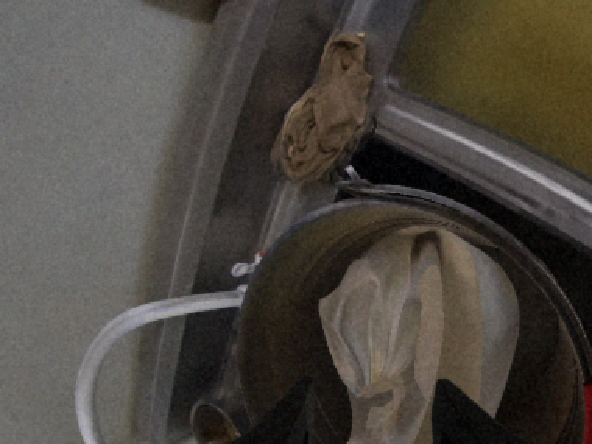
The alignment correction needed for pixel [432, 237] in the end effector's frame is 4.3 cm to the right and 1.8 cm down.
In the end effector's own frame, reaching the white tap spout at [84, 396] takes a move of 22.5 cm to the left, 14.5 cm down and 11.8 cm forward.
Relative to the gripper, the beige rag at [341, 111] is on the left.
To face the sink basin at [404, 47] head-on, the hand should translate 4.1 cm to the right and 11.7 cm up.
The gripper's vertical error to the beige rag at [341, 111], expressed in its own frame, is 4.8 cm up.
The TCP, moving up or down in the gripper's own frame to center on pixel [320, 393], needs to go 24.4 cm down.
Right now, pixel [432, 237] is 17.1 cm from the gripper tips.
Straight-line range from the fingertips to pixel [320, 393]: 36.0 cm.
